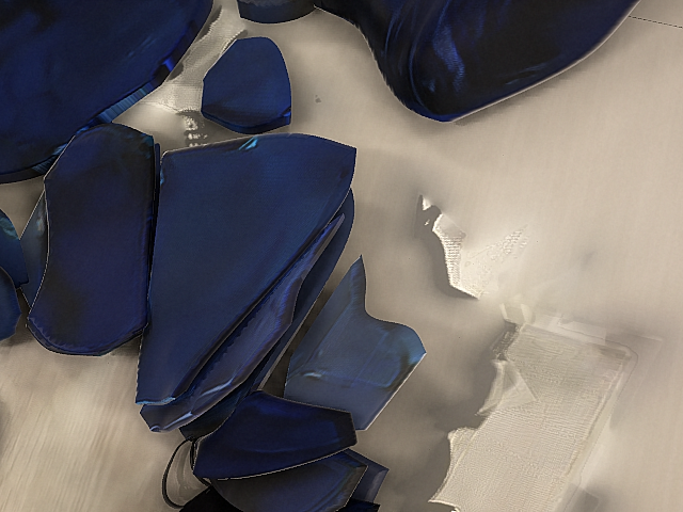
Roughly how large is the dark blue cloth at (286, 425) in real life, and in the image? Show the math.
Real size: about 11.1 cm
Edge pixels: (195, 446), (350, 412)
Apparent size = sqrt((350 - 195)^2 + (446 - 412)^2) = 159 px
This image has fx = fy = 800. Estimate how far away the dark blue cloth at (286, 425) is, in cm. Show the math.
Depth = focal length * real size / apparent size = 800 * 11.1 / 159 = 55.8 cm
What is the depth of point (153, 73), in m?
0.663
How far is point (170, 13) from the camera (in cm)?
67.2
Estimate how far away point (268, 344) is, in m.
0.544
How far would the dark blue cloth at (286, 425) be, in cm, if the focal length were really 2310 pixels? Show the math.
Depth = focal length * real size / apparent size = 2310 * 11.1 / 159 = 161.3 cm
